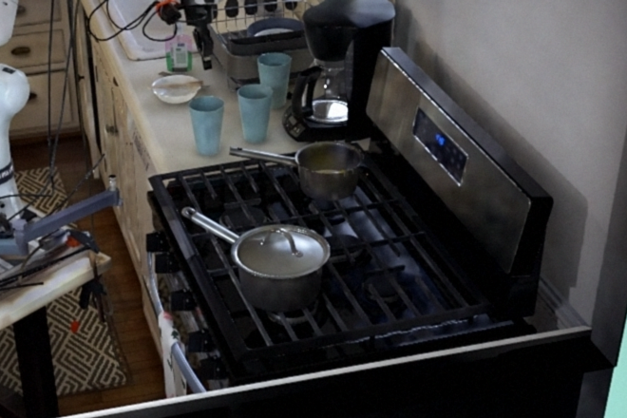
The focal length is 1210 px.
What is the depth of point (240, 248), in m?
2.424
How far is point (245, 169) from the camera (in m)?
2.878
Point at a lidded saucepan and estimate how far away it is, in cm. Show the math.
Position in the image: (283, 298)
Endpoints: (241, 289), (320, 289)
Size in pixels = 320 - 241 = 79 px
Physical size ~ 15.6 cm
Depth = focal length * physical size / size in pixels = 1210 * 15.6 / 79 = 238.9 cm
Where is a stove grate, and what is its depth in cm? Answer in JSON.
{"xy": [197, 268], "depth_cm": 254.5}
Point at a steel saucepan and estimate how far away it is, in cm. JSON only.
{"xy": [315, 157], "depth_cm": 281.2}
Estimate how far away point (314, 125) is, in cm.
302.9
